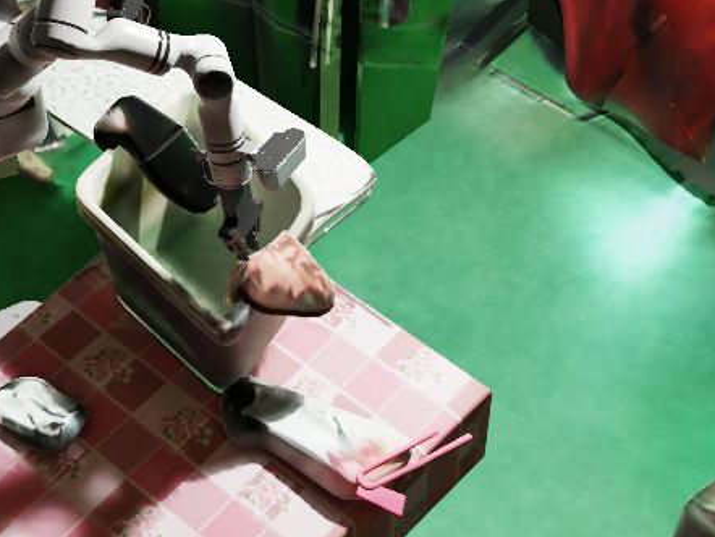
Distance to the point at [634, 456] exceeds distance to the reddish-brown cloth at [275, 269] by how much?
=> 3.3 feet
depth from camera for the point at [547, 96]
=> 13.1 feet
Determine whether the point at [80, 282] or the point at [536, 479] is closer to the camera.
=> the point at [80, 282]
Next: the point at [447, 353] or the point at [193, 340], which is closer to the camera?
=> the point at [193, 340]
